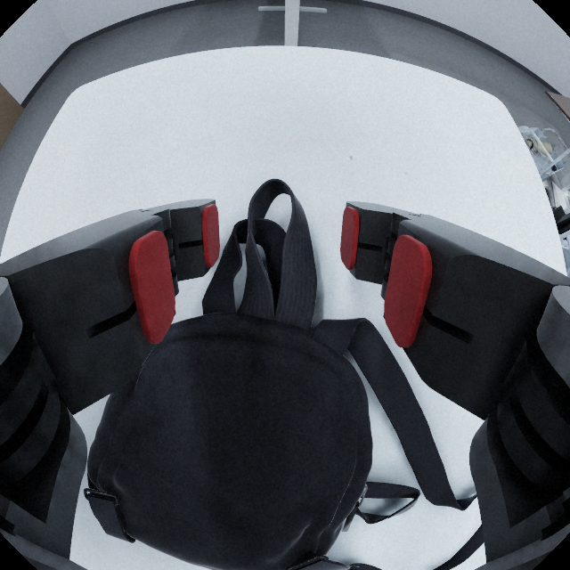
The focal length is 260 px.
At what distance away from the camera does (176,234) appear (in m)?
0.12

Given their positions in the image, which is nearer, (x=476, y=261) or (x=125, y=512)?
(x=476, y=261)

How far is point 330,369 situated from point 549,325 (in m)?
0.14

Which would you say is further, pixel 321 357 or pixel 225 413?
pixel 321 357

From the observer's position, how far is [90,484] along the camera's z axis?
0.14 m

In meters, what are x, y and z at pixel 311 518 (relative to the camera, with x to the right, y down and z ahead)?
(0.017, 0.153, 0.121)

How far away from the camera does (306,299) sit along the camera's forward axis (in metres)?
0.17

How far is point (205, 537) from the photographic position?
11.1 cm

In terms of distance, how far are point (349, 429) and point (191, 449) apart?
0.321 ft

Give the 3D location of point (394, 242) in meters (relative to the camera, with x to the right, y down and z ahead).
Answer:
(0.049, -0.019, 0.110)

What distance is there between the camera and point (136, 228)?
0.223 feet

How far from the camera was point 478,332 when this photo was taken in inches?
1.99

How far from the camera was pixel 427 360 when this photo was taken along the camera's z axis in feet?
0.21

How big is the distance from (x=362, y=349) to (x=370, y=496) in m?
0.14

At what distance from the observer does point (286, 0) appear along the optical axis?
0.79 m

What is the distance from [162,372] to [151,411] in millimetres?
28

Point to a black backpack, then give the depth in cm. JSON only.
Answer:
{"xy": [241, 456], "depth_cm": 12.8}

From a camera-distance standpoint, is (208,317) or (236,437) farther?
(208,317)
